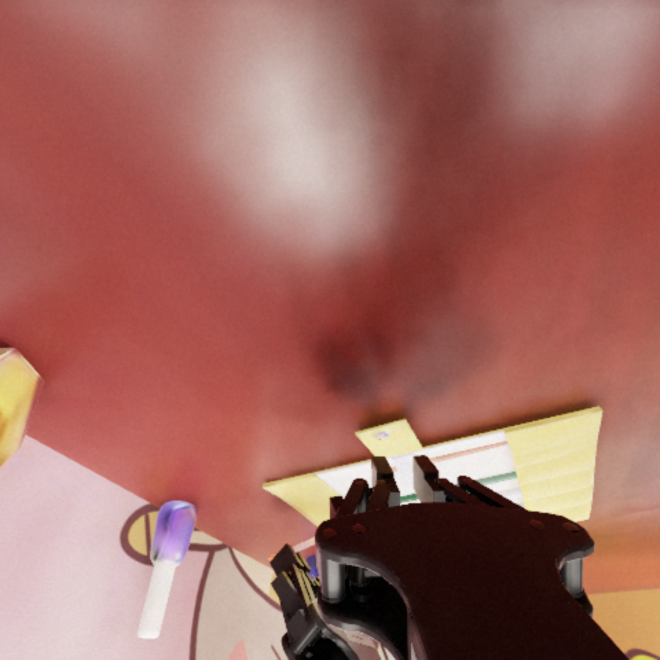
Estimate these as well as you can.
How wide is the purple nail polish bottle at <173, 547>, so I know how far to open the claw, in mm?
around 28 millimetres

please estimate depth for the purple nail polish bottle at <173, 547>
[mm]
around 267 millimetres

